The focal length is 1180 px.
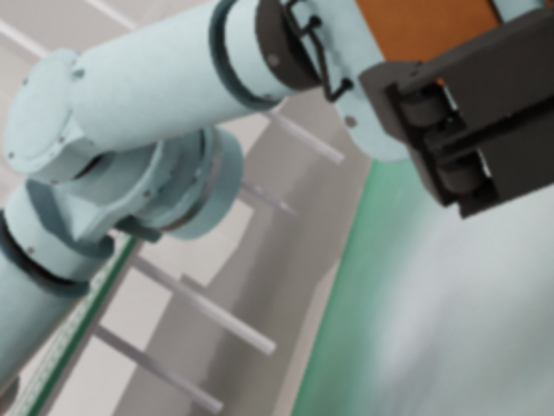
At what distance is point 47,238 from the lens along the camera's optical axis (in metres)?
0.562

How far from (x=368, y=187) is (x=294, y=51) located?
1.653 feet

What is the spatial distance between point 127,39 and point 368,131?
0.116 metres

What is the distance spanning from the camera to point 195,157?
569 millimetres

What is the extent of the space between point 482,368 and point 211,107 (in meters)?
0.155

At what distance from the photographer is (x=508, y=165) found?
0.343 m

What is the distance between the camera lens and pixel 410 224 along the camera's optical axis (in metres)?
0.743

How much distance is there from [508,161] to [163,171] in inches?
9.38

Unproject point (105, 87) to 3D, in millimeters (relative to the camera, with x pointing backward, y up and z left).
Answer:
(-486, 50, 71)

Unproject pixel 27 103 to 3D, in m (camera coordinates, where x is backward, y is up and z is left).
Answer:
(-0.543, 0.049, 0.117)

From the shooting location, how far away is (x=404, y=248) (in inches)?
28.41

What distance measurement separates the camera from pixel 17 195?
57.5 centimetres

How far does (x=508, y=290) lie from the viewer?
1.719 feet

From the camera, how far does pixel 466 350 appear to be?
0.526m

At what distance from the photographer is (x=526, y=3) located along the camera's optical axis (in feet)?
1.237

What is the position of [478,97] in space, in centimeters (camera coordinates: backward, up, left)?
(-33.4, 3.1, -5.5)
